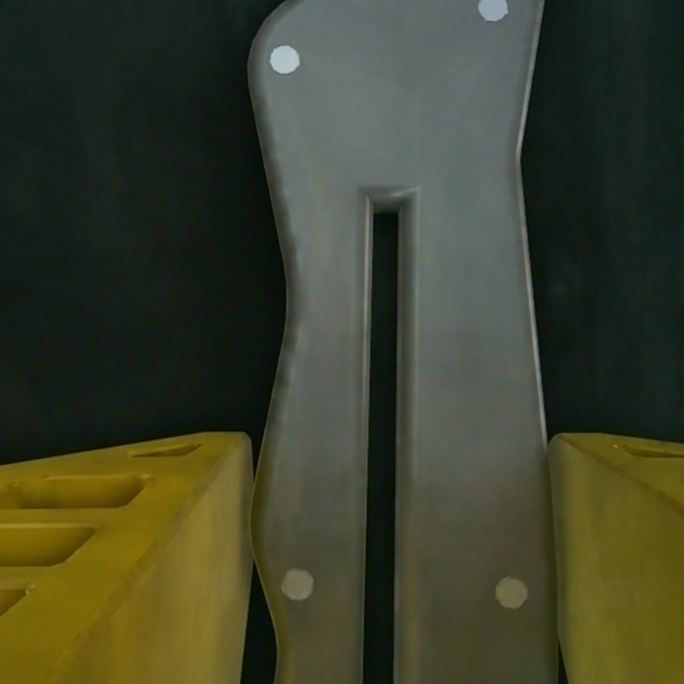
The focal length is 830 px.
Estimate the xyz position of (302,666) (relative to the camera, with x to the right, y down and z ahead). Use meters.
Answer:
(-0.004, 0.031, 0.080)

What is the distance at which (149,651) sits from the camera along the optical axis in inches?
1.78

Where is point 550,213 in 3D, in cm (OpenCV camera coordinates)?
(2.7, -1.7, 10.8)

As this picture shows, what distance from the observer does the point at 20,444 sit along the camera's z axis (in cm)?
9.0

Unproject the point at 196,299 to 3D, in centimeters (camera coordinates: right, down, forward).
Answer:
(-1.7, -0.5, 10.0)

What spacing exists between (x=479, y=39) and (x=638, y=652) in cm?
5.7

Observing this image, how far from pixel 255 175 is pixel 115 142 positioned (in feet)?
0.06

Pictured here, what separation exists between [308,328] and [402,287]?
1.0 cm

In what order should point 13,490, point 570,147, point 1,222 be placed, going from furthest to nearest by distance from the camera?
point 570,147 → point 1,222 → point 13,490

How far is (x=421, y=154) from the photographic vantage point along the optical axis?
81mm

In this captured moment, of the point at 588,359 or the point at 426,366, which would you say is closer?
the point at 426,366

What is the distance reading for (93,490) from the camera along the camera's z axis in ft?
0.21

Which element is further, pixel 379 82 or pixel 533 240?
pixel 533 240

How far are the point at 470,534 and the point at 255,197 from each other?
4.8 centimetres

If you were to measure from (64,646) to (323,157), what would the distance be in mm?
57

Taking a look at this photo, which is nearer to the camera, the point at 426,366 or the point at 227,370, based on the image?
the point at 426,366

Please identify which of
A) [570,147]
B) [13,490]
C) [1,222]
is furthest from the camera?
[570,147]

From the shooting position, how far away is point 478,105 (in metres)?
0.08

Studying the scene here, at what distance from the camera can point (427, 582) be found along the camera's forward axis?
80mm

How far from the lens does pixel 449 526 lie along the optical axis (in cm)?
8.0

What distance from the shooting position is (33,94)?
0.288ft

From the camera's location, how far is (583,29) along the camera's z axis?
0.341 feet
